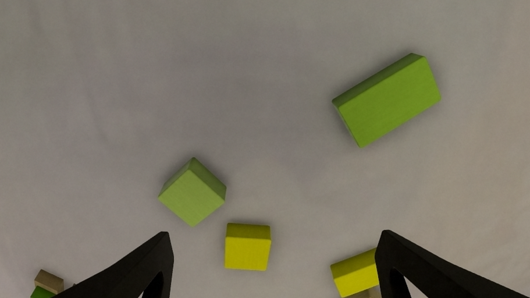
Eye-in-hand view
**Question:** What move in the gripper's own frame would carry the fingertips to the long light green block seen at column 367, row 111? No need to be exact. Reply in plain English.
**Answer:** Seen from the gripper's frame, the fingertips reach the long light green block seen at column 367, row 111 by moving 2 in to the right, 1 in up and 2 in forward.

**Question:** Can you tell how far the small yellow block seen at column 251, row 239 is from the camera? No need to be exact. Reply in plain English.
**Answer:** The camera's distance to the small yellow block seen at column 251, row 239 comes out to 7 in.

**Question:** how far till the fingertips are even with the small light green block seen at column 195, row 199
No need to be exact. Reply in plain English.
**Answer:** Counting only the direction the gripper points, the small light green block seen at column 195, row 199 is ahead of the jaw tips by 2 in.

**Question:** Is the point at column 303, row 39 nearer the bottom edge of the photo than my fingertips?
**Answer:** No.

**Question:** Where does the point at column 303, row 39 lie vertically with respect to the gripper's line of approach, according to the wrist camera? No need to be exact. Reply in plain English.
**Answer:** For the arm to point straight at the point at column 303, row 39, its up/down shift in the gripper's own frame is 3 in up.

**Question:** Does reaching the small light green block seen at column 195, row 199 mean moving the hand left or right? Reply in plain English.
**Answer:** To grasp the small light green block seen at column 195, row 199, the jaws have to slide left.

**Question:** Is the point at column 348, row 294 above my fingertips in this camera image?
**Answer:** No.

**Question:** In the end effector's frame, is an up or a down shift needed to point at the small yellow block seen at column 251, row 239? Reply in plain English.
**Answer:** To aim directly at the small yellow block seen at column 251, row 239, the end effector must shift, in its own frame, down.

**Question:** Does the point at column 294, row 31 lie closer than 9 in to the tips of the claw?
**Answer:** yes

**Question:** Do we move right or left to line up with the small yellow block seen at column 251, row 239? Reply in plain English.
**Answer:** To line up with the small yellow block seen at column 251, row 239, the gripper must shift left.

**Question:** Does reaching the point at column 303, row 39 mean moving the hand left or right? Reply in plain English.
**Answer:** The side of the gripper that the point at column 303, row 39 is on is the right.

